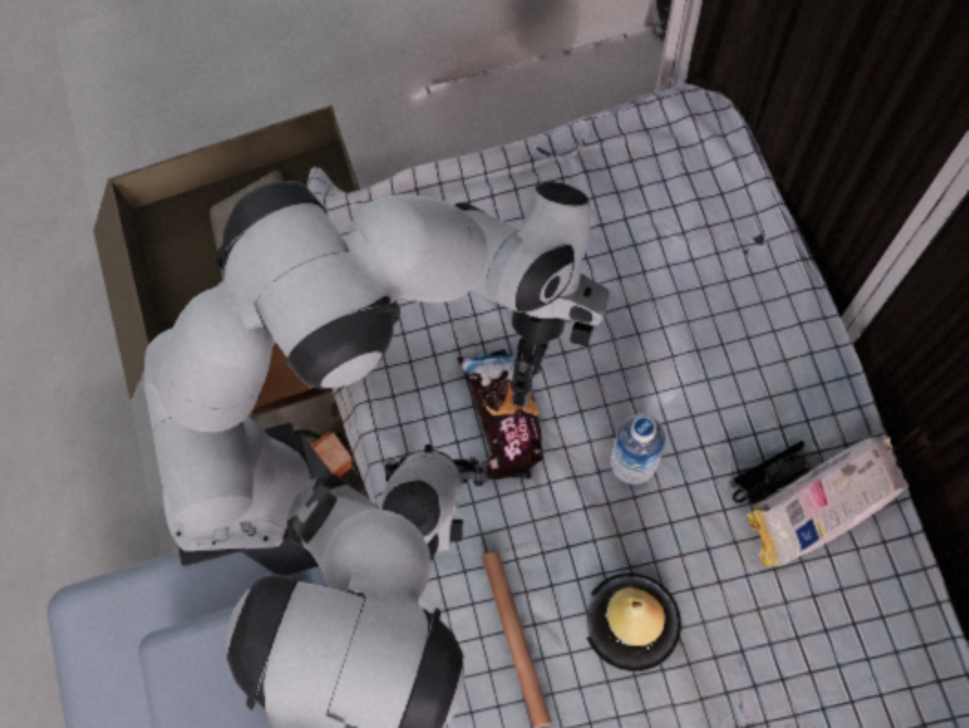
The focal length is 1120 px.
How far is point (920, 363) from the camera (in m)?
1.549
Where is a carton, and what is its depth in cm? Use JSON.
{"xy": [130, 335], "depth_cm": 221.0}
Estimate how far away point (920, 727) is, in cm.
146.0
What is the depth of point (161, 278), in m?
2.291
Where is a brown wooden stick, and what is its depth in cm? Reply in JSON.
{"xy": [503, 593], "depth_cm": 156.3}
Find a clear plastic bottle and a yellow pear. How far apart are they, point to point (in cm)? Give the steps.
Clear plastic bottle: at (628, 460), depth ≈ 149.0 cm
Yellow pear: at (638, 626), depth ≈ 144.1 cm
Offset in the image plane ≈ 20.9 cm
Depth offset = 149.0 − 144.1 = 4.9 cm
Distance = √(offset in the image plane² + depth offset²) = √(20.9² + 4.9²) = 21.5 cm
